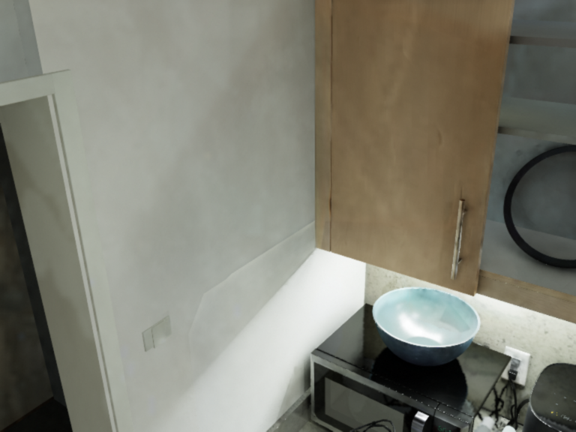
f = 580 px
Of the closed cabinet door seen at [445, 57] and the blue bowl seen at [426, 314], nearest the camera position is the closed cabinet door.
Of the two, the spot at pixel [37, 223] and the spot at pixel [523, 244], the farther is the spot at pixel [523, 244].
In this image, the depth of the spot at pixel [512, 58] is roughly 143 cm.
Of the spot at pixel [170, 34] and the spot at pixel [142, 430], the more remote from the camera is the spot at pixel [142, 430].
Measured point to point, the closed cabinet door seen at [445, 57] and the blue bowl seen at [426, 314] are 84 cm apart.
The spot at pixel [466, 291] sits 139 cm from the camera.
